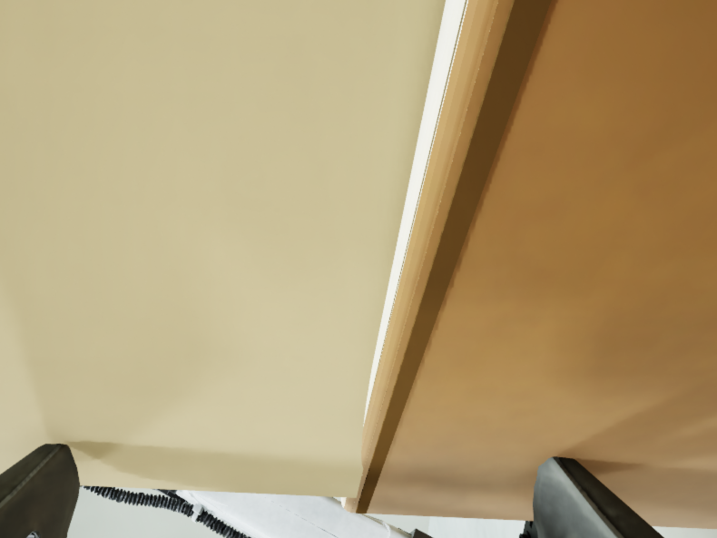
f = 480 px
What's the depth of the point at 122,497 in this frame?
(A) 8 inches
(B) 4 inches
(C) 15 inches
C

Can you see whether the point at 254,496 or the point at 505,389 is farther from the camera?
(A) the point at 505,389
(B) the point at 254,496
B

Of the two, the point at 318,451 and the point at 641,513, which one is farther back?
(A) the point at 318,451
(B) the point at 641,513
B

Nearer to camera: the point at 144,269, or the point at 586,73?
(A) the point at 586,73
(B) the point at 144,269
A

